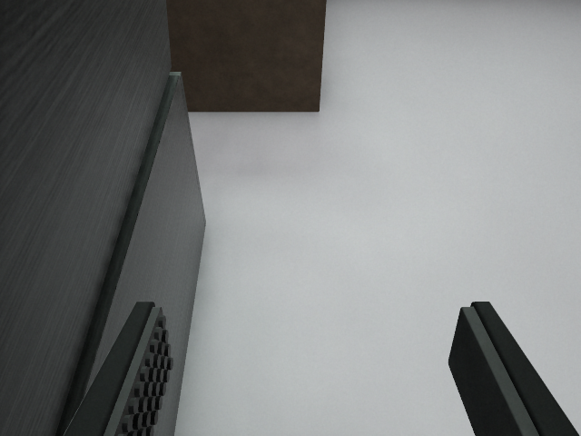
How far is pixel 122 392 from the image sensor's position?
94 mm

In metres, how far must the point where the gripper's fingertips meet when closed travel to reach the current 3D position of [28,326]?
0.192

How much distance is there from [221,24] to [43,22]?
0.761 metres

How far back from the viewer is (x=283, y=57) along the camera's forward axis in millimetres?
1006

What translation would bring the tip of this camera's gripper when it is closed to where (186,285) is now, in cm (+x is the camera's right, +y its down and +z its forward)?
(-15.3, 7.2, 53.4)

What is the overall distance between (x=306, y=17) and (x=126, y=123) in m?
0.639

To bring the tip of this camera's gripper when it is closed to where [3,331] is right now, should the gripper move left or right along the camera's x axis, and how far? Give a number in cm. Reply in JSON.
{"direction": "left", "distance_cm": 14.4}

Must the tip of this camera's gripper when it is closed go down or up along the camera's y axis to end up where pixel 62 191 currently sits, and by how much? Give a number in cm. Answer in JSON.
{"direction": "up", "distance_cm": 4.0}

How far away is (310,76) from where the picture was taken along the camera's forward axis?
3.409ft

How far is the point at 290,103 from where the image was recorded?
3.561 ft

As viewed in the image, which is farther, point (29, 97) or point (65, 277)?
point (65, 277)

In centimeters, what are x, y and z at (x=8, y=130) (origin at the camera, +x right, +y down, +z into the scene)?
(-13.2, -4.1, 22.0)

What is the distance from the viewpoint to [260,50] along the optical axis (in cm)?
99.4

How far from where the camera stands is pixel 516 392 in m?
0.094

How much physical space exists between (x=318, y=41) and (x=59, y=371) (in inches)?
33.57

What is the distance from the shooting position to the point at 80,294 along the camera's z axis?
32.9cm

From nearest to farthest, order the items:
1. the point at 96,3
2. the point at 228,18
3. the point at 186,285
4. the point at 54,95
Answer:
the point at 54,95
the point at 96,3
the point at 186,285
the point at 228,18

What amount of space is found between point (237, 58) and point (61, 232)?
31.43 inches

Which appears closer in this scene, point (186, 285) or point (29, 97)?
point (29, 97)

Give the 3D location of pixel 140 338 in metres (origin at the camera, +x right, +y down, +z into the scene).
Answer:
(-0.034, 0.027, 0.107)

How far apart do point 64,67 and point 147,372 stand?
0.785 ft

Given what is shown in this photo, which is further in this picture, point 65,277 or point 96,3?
point 96,3

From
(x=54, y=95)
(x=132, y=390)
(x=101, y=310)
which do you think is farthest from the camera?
(x=101, y=310)

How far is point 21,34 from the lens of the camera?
227 millimetres

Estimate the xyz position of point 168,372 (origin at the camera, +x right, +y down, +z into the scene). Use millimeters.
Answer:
(-31, 39, 119)

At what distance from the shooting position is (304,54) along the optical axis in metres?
1.001

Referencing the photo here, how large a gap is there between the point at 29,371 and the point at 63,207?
96 mm
